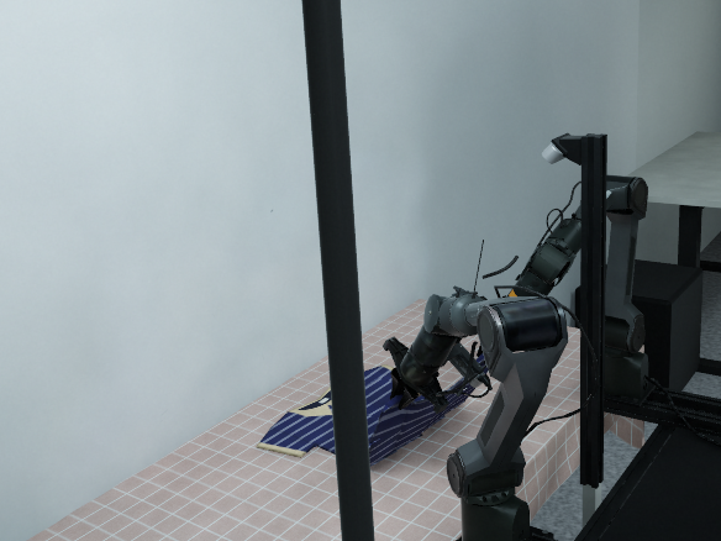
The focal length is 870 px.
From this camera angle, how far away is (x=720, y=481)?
4.931ft

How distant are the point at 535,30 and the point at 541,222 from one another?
0.659 m

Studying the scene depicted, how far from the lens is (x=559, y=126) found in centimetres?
307.9

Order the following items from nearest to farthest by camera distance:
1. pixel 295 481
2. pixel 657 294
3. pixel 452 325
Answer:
pixel 452 325 → pixel 295 481 → pixel 657 294

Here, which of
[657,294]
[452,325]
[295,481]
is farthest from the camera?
[657,294]

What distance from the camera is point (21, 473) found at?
139.1 centimetres

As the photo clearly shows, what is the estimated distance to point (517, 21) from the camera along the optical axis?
2694 mm

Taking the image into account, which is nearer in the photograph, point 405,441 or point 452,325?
point 452,325

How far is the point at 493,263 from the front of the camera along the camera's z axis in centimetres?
275.5

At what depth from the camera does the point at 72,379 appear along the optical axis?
1448mm

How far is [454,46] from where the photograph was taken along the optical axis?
238.2cm

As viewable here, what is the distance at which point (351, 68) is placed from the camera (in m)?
1.991

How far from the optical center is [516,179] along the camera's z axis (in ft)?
9.276

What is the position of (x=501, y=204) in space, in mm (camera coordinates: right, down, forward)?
(448, -211, 2756)

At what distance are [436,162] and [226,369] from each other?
0.919 metres

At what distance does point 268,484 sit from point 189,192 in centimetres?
54.7

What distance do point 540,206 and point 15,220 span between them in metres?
2.055

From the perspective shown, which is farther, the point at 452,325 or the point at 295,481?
the point at 295,481

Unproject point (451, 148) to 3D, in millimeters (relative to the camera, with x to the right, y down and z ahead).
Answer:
(256, -343, 2436)

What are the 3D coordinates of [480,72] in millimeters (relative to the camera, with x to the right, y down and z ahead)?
(354, -581, 2529)

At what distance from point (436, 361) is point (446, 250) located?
1.143 meters

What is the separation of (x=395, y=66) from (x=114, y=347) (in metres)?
1.038
